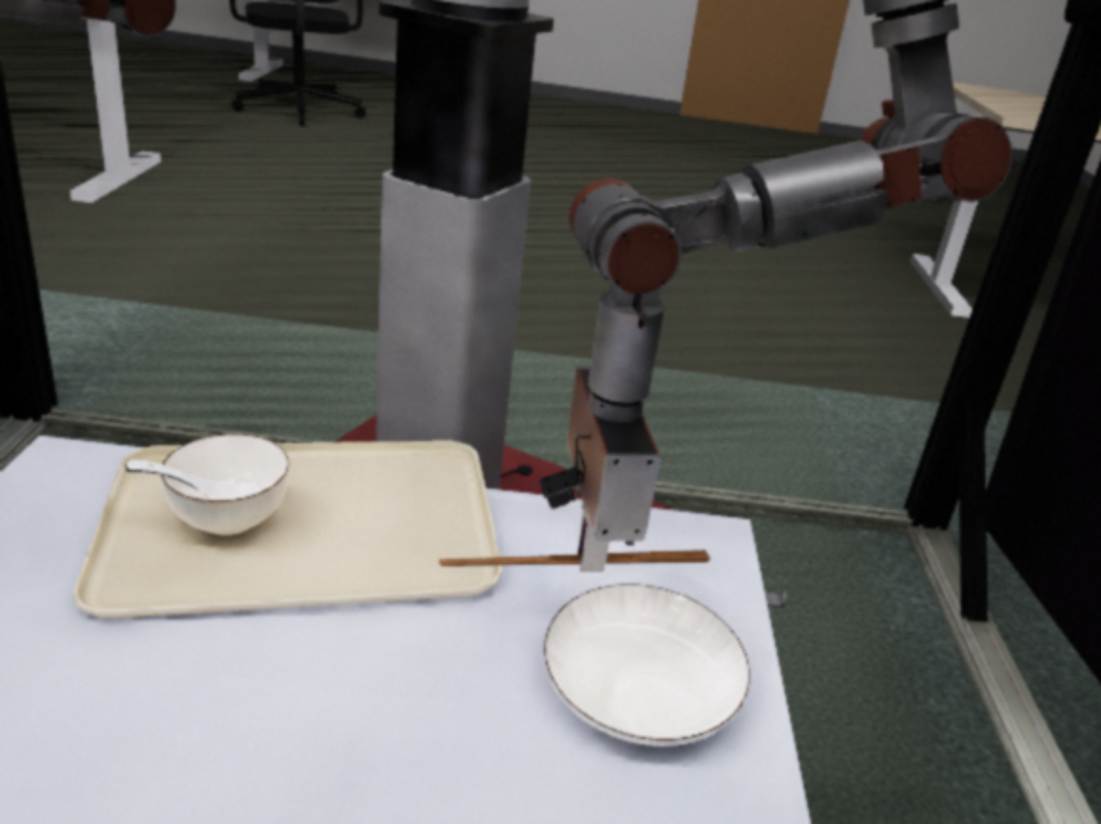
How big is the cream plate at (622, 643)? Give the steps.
True size ~ 18.2 cm
Edges: (546, 639), (748, 690)
Size in pixels = sqrt((748 - 546)**2 + (690 - 639)**2) = 208 px
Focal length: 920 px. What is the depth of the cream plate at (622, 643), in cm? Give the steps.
Distance from the camera = focal length * true size / size in pixels = 920 * 18.2 / 208 = 80.5 cm
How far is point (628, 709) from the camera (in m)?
0.79
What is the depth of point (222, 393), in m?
2.29
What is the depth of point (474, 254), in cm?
111.6
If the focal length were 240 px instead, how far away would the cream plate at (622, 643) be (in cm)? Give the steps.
Distance from the camera = focal length * true size / size in pixels = 240 * 18.2 / 208 = 21.0 cm
